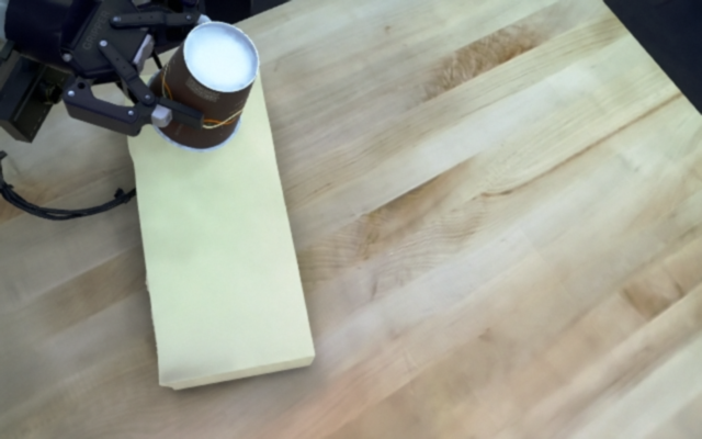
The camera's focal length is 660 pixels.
Depth to the brown paper cup at (206, 56), please. Tell me briefly.
About 52.4 centimetres from the camera.
Depth to point (580, 289), please. Tell me briefly.
About 71.0 centimetres from the camera.
Depth to point (310, 392), please. Tell me briefly.
About 62.8 centimetres from the camera.
Depth to point (666, 20), please. Tell me briefly.
About 206.5 centimetres from the camera.
